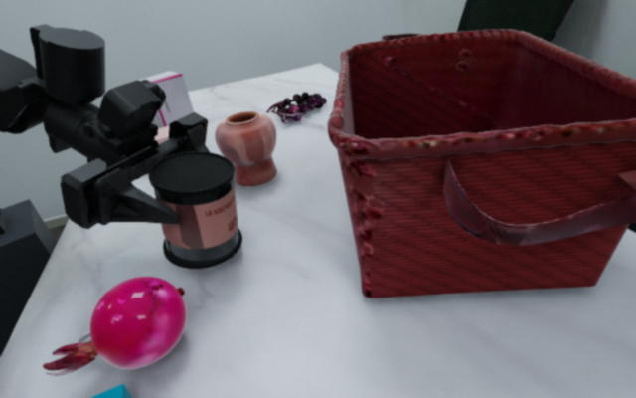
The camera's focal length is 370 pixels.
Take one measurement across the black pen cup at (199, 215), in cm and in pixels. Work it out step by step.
True size ≈ 13.4 cm
Edges: (187, 152), (210, 267)
Apparent size = √((210 − 187)² + (267 − 152)²) = 117 px
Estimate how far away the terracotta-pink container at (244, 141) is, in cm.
59.5
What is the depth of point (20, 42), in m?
1.558
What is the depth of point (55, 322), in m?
0.399
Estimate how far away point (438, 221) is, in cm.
30.3
